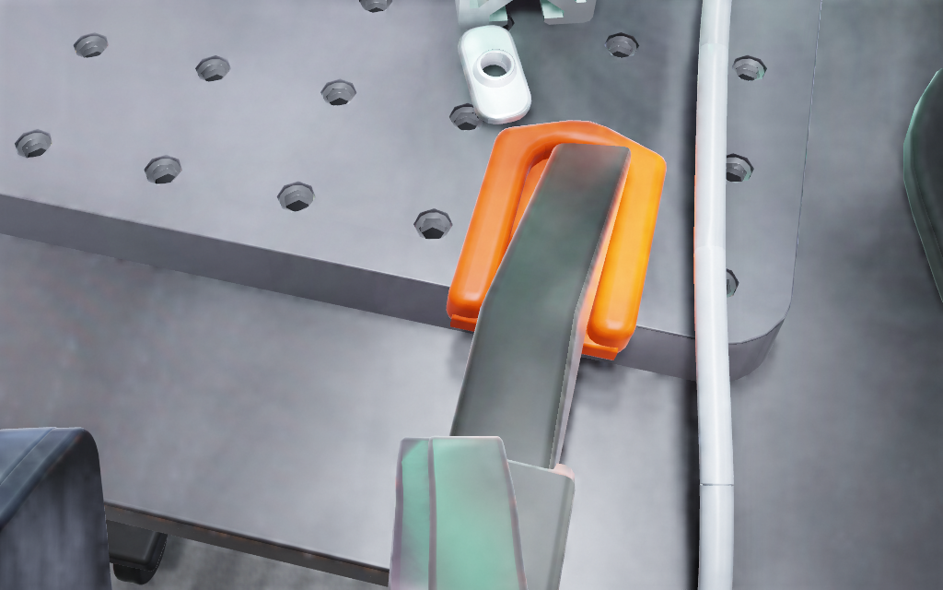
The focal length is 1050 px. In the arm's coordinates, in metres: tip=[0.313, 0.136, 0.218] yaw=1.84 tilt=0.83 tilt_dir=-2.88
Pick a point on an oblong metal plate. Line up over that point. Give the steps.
Oblong metal plate: at (491, 101)
Spot straight below the gripper: below the picture
Gap right in the picture ≈ 0.020 m
Gap up in the picture ≈ 0.110 m
Picture right, in the arm's axes = (cos(yaw), sin(yaw)) = (cos(1.84), sin(1.84)) = (-0.266, 0.964)
Picture up, in the arm's axes = (-sin(yaw), cos(yaw)) = (-0.964, -0.266)
Move = gap right * picture right + gap up * picture up = 0.020 * (-0.266, 0.964) + 0.110 * (-0.964, -0.266) = (-0.111, -0.010) m
Goal = tip + move = (0.313, 0.136) + (-0.111, -0.010) = (0.202, 0.126) m
Distance to move = sqrt((-0.111)^2 + (-0.010)^2) = 0.111 m
Lined up before the move (within 0.02 m)? 0.111 >= 0.02, so no
